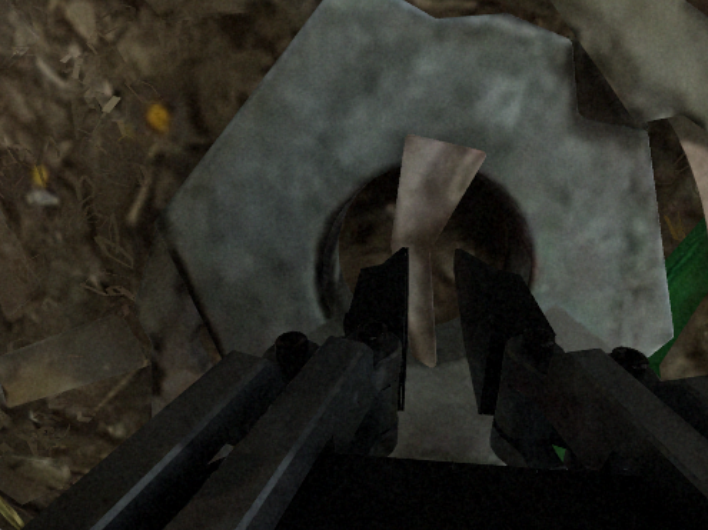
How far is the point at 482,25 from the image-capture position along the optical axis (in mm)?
111

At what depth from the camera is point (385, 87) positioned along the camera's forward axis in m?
0.120

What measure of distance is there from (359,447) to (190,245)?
100 millimetres

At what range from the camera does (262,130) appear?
0.128 m

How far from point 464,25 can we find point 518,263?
0.082 metres

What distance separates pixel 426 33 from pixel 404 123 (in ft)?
0.085

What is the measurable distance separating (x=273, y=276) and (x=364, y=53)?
77mm

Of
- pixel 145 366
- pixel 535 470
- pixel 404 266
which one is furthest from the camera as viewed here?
pixel 145 366

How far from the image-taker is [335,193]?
0.130 meters

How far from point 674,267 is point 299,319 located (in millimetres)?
153

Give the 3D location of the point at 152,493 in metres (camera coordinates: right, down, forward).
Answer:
(-0.018, 0.021, 0.039)

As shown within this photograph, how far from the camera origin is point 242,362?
0.053 meters

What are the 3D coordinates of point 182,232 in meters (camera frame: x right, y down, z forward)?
(-0.058, -0.011, 0.141)

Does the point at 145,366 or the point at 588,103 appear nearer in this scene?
the point at 588,103

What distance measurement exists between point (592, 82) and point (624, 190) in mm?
35

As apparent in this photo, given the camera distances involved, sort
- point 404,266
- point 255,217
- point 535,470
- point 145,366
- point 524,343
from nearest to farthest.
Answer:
1. point 535,470
2. point 524,343
3. point 404,266
4. point 255,217
5. point 145,366

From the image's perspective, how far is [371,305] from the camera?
0.082 m

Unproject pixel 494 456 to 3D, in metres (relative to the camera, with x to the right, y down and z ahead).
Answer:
(0.054, 0.074, 0.150)

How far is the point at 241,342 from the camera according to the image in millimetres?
149

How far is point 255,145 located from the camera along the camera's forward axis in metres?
0.129

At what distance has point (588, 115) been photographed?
0.115 metres

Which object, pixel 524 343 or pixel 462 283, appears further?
pixel 462 283

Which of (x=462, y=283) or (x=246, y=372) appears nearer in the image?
(x=246, y=372)
